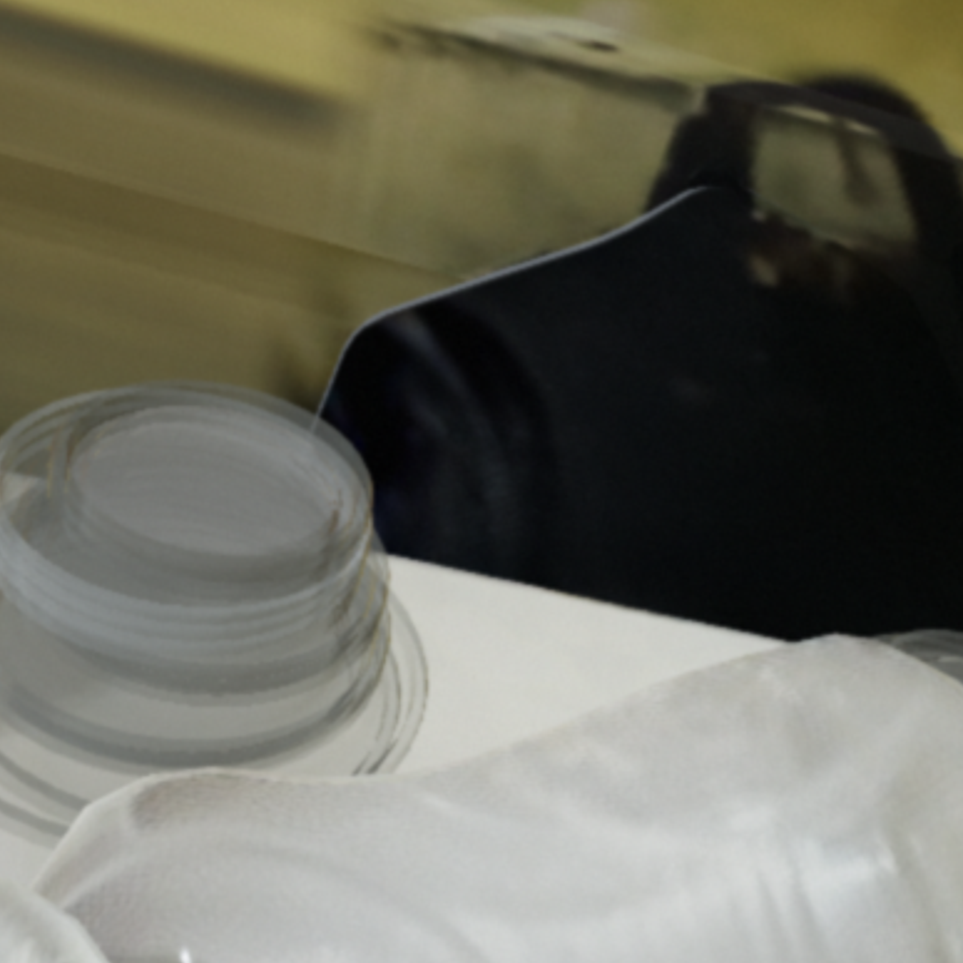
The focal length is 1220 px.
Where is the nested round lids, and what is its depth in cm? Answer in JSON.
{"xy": [192, 486], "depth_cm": 18.1}
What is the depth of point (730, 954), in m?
0.129
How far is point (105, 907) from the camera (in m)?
0.118
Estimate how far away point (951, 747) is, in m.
0.143
